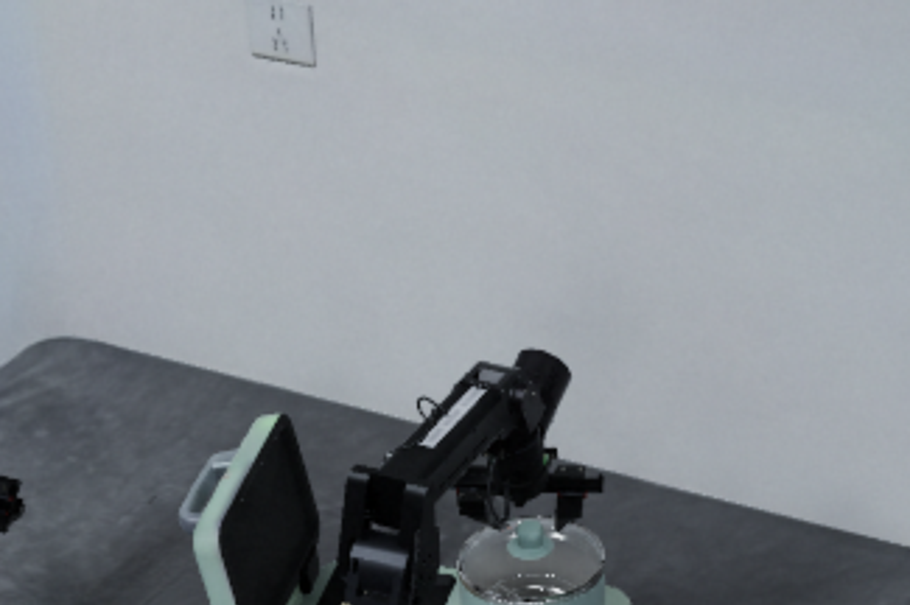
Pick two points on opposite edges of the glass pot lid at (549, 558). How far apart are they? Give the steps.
True size ≈ 15.4 cm
Edge pixels: (459, 558), (604, 558)
Size in pixels = 604 - 459 = 145 px
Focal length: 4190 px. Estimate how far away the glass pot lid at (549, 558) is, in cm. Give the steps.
Depth = focal length * true size / size in pixels = 4190 * 15.4 / 145 = 445.0 cm
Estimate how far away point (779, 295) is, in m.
4.61
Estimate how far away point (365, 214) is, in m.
4.86
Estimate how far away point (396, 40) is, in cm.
470.2
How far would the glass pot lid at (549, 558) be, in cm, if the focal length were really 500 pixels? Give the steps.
Depth = focal length * true size / size in pixels = 500 * 15.4 / 145 = 53.1 cm
